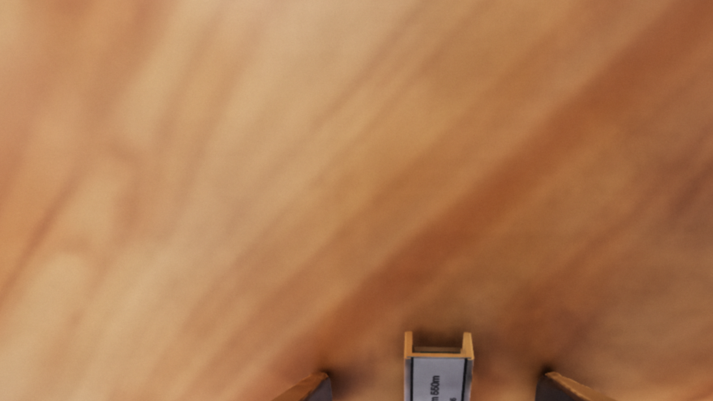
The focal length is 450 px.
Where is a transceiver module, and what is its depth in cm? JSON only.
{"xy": [433, 394], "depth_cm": 8.9}
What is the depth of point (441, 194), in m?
0.077
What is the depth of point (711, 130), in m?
0.070
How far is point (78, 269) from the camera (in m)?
0.086
